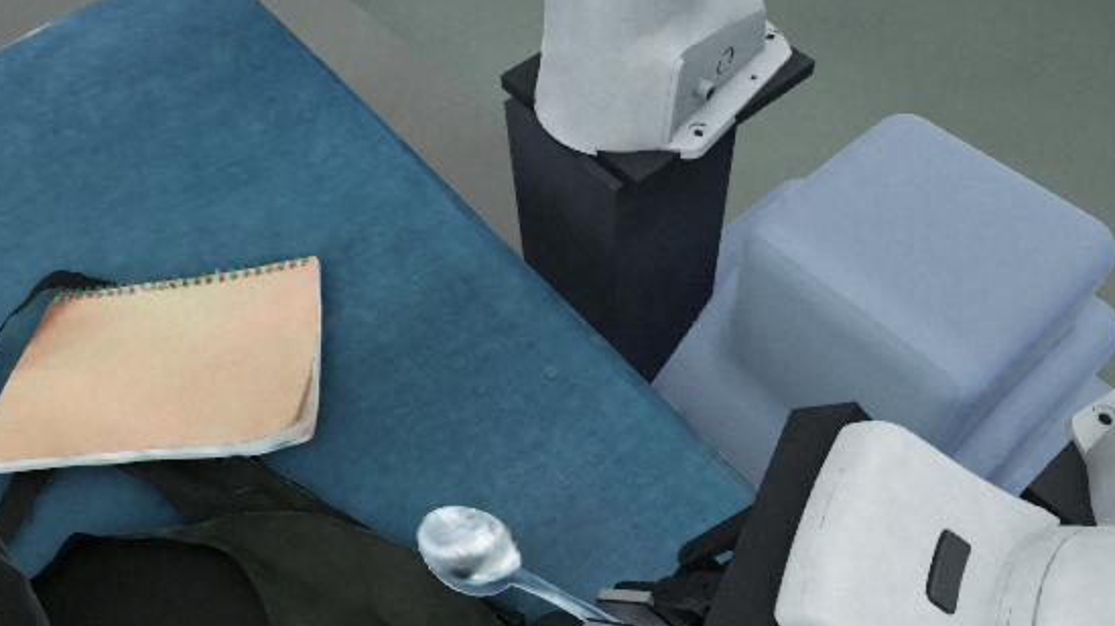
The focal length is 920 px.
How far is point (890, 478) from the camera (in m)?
0.245
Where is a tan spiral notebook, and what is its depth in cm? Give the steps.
Location: (185, 370)
Opposite edges: (12, 373), (320, 351)
Apparent span = √((320 − 12)² + (373 − 351)²) = 309 px
True span ≈ 21.0 cm
Depth = focal length × true span / apparent span = 920 × 21.0 / 309 = 62.5 cm
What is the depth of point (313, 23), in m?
2.159
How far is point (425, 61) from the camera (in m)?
2.048
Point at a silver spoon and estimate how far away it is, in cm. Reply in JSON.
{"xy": [451, 543], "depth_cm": 45.1}
